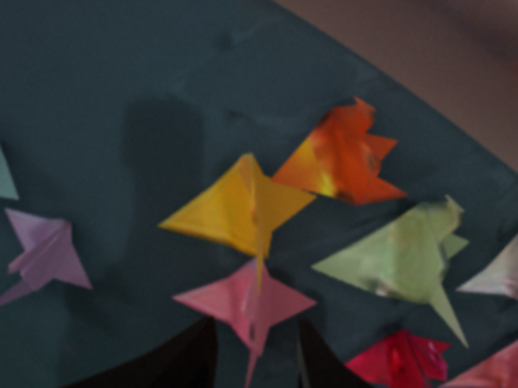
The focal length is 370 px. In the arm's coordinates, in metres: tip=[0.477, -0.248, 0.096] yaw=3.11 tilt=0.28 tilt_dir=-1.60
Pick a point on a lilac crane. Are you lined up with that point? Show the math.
Lilac crane: pixel (45, 248)
Where the gripper would land: (262, 305)
Gap right in the picture ≈ -0.086 m
Gap up in the picture ≈ 0.017 m
Picture right, in the arm's axes = (cos(yaw), sin(yaw)) = (cos(3.11), sin(3.11)) = (-1.000, 0.032)
Picture up, in the arm's axes = (-sin(yaw), cos(yaw)) = (-0.032, -1.000)
Move = gap right * picture right + gap up * picture up = -0.086 * (-1.000, 0.032) + 0.017 * (-0.032, -1.000) = (0.085, -0.020) m
Target = tip + move = (0.477, -0.248) + (0.085, -0.020) = (0.562, -0.268) m
Distance to move = sqrt(0.085^2 + (-0.020)^2) = 0.087 m
Lined up (within 0.02 m)? 0.087 >= 0.02, so no
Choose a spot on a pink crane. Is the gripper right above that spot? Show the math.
Pink crane: pixel (274, 305)
Where the gripper would land: (262, 305)
Gap right in the picture ≈ 0.004 m
Gap up in the picture ≈ -0.002 m
Picture right, in the arm's axes = (cos(yaw), sin(yaw)) = (cos(3.11), sin(3.11)) = (-1.000, 0.032)
Picture up, in the arm's axes = (-sin(yaw), cos(yaw)) = (-0.032, -1.000)
Move = gap right * picture right + gap up * picture up = 0.004 * (-1.000, 0.032) + (-0.002) * (-0.032, -1.000) = (-0.004, 0.002) m
Target = tip + move = (0.477, -0.248) + (-0.004, 0.002) = (0.473, -0.246) m
Distance to move = sqrt((-0.004)^2 + 0.002^2) = 0.004 m
Lined up (within 0.02 m)? 0.004 < 0.02, so yes
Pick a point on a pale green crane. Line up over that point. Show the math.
Pale green crane: pixel (368, 262)
Where the gripper would land: (262, 305)
Gap right in the picture ≈ 0.040 m
Gap up in the picture ≈ 0.015 m
Picture right, in the arm's axes = (cos(yaw), sin(yaw)) = (cos(3.11), sin(3.11)) = (-1.000, 0.032)
Picture up, in the arm's axes = (-sin(yaw), cos(yaw)) = (-0.032, -1.000)
Move = gap right * picture right + gap up * picture up = 0.040 * (-1.000, 0.032) + 0.015 * (-0.032, -1.000) = (-0.040, -0.014) m
Target = tip + move = (0.477, -0.248) + (-0.040, -0.014) = (0.437, -0.262) m
Distance to move = sqrt((-0.040)^2 + (-0.014)^2) = 0.042 m
Lined up before moving (within 0.02 m)? 0.042 >= 0.02, so no
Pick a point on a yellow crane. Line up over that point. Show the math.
Yellow crane: pixel (238, 221)
Where the gripper would land: (262, 305)
Gap right in the picture ≈ -0.009 m
Gap up in the picture ≈ 0.032 m
Picture right, in the arm's axes = (cos(yaw), sin(yaw)) = (cos(3.11), sin(3.11)) = (-1.000, 0.032)
Picture up, in the arm's axes = (-sin(yaw), cos(yaw)) = (-0.032, -1.000)
Move = gap right * picture right + gap up * picture up = -0.009 * (-1.000, 0.032) + 0.032 * (-0.032, -1.000) = (0.008, -0.032) m
Target = tip + move = (0.477, -0.248) + (0.008, -0.032) = (0.485, -0.280) m
Distance to move = sqrt(0.008^2 + (-0.032)^2) = 0.033 m
Lined up before moving (within 0.02 m)? 0.033 >= 0.02, so no
